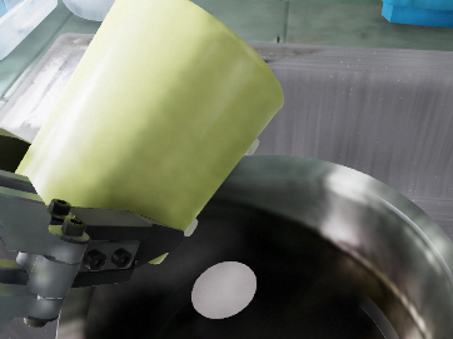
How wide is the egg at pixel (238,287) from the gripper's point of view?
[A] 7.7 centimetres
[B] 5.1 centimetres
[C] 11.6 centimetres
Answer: [B]
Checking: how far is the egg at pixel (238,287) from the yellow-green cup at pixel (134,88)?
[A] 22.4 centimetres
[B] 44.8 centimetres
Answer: [A]
